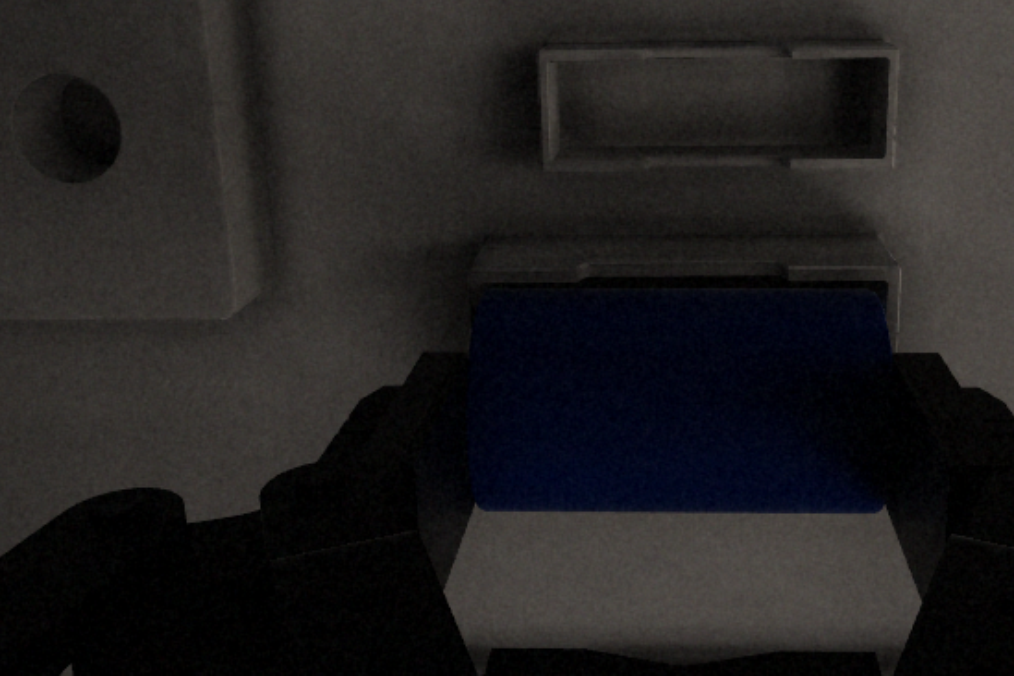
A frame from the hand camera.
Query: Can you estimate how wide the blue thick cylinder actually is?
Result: 3.2cm
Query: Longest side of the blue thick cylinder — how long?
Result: 5.8cm
